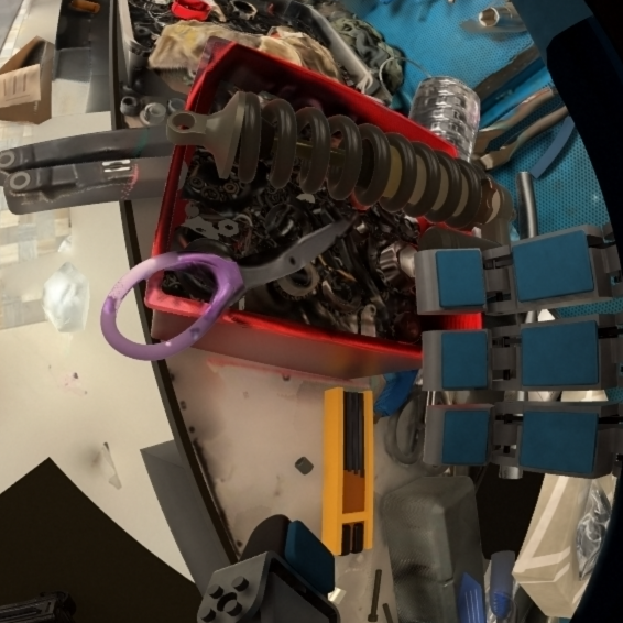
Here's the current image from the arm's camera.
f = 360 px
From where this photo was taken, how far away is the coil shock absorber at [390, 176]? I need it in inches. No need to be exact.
8 inches
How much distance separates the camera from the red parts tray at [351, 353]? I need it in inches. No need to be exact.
9 inches
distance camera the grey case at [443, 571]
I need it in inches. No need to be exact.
10 inches
